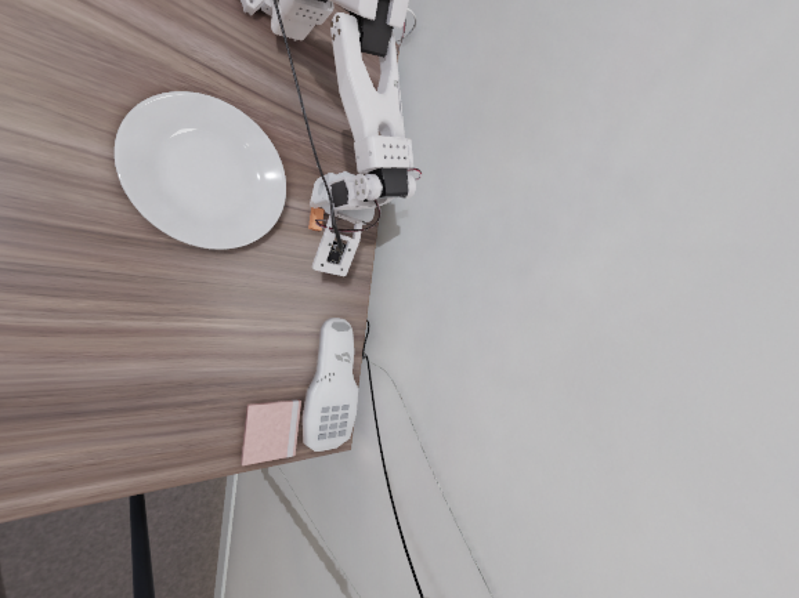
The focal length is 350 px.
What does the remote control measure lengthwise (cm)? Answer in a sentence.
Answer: Taking its longest dimension, the remote control measures about 20.6 centimeters.
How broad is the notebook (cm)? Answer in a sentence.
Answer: The physical width of the notebook comes out to 7.5 centimeters.
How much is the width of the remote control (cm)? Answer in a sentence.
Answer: The remote control measures 7.7 centimeters across.
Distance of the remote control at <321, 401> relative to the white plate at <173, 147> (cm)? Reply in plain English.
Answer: Straight-line distance, the white plate at <173, 147> to the remote control at <321, 401>: 37.2 centimeters.
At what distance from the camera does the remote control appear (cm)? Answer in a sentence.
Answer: The camera is separated from the remote control by 53.0 centimeters.
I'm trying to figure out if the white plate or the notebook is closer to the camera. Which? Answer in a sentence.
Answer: Of the white plate and the notebook, the lower depth value goes to the white plate.
